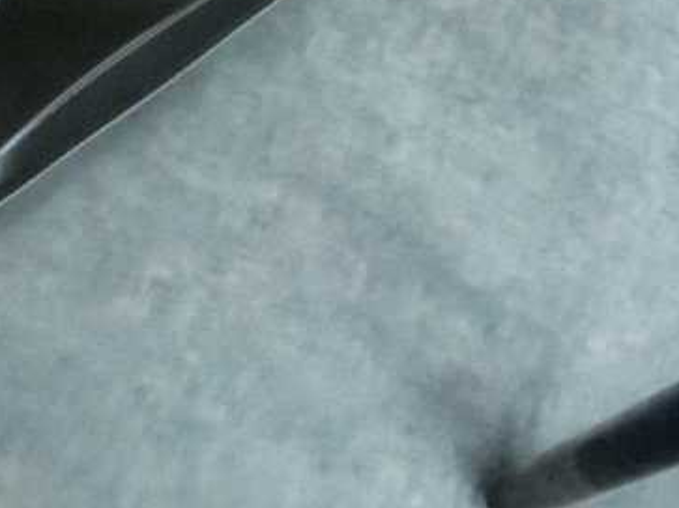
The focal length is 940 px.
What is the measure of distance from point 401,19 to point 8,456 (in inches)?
7.52

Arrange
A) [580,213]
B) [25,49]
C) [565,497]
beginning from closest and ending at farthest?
[25,49]
[565,497]
[580,213]

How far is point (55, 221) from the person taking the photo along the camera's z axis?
26.3 cm

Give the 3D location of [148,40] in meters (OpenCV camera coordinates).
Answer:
(-0.051, -0.058, 0.262)

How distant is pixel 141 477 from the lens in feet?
0.86

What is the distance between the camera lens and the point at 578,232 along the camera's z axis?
0.32m

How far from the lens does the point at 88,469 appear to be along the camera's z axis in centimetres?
25.8

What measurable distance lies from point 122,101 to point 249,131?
0.04 metres

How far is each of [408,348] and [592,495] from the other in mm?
73

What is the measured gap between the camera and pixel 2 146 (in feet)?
0.78

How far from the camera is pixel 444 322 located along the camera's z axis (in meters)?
0.31

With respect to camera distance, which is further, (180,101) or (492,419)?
(492,419)

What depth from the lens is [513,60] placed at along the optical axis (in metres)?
0.33

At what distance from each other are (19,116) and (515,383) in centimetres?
17.8

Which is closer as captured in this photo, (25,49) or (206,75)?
(25,49)

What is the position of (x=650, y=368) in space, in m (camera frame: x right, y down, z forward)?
(0.114, 0.042, 0.337)

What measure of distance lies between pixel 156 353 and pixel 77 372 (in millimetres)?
22

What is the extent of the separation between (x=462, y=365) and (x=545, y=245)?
4.9 cm

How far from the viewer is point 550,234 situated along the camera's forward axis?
31.5 cm

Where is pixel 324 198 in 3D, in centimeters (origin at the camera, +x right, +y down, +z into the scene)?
(-0.5, -1.7, 29.9)

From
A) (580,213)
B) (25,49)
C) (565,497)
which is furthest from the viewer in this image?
(580,213)

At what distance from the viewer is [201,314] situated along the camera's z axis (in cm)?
27.7

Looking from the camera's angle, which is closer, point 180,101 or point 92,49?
point 92,49
